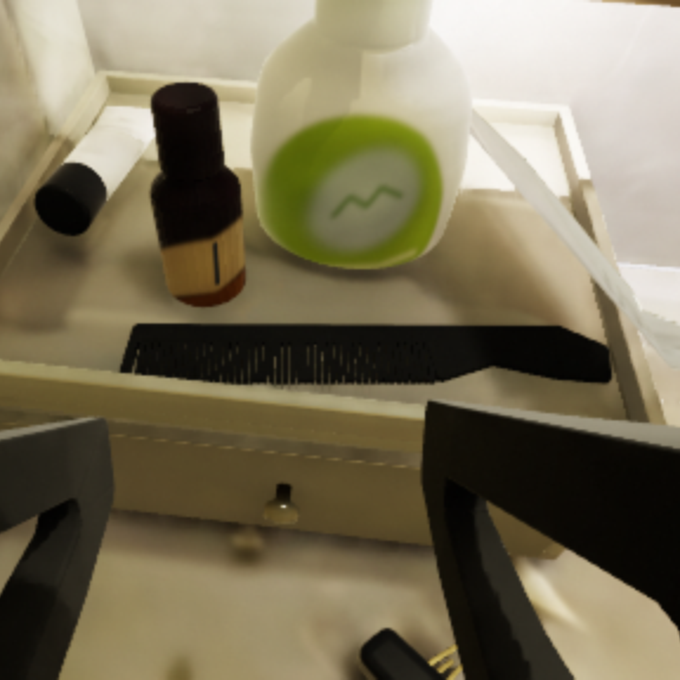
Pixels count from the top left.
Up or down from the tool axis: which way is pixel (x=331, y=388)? In the gripper's frame, the vertical direction toward pixel (x=331, y=388) is down.
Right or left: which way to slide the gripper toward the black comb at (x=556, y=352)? The black comb? right.
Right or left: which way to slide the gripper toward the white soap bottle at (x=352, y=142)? The white soap bottle at (x=352, y=142)? right.
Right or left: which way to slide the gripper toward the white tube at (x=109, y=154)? The white tube at (x=109, y=154)? left.
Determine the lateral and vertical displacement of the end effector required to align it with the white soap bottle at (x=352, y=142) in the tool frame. The in-plane displacement from the gripper axis to the white soap bottle at (x=352, y=142) amounts to 0.9 inches to the right and 1.8 inches up.
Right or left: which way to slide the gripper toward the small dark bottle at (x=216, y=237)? The small dark bottle at (x=216, y=237)? left.
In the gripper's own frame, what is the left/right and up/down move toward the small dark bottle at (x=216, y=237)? Shift 1.0 inches to the left and 0.6 inches up.
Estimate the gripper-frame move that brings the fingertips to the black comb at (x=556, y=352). Using the gripper's own axes, the move from the fingertips to the black comb at (x=556, y=352) is 3.9 inches to the right, 1.1 inches down and 4.9 inches forward.
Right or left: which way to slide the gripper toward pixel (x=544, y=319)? Pixel (x=544, y=319)? right.
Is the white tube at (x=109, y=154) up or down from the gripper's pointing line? For pointing at the white tube at (x=109, y=154), the required vertical shift in the gripper frame is up.
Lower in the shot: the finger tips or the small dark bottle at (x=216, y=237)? In the shot, the finger tips appear lower than the small dark bottle at (x=216, y=237).
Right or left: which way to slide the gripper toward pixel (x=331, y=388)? Pixel (x=331, y=388)? right.
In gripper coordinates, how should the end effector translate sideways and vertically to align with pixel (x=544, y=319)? The alignment correction needed for pixel (x=544, y=319) in the gripper frame is 4.0 inches to the right and 0.8 inches down.
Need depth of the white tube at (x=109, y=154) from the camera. I'd say 10.7 inches.
